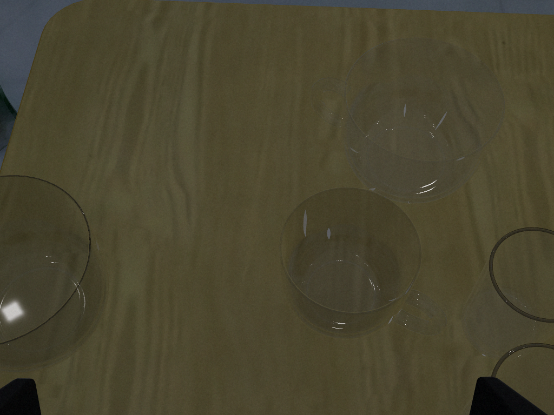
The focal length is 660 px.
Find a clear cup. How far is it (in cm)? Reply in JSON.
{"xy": [393, 98], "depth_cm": 47.7}
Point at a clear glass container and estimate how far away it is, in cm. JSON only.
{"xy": [358, 232], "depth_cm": 41.9}
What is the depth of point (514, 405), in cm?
9.5
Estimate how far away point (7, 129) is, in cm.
138.2
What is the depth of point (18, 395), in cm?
10.1
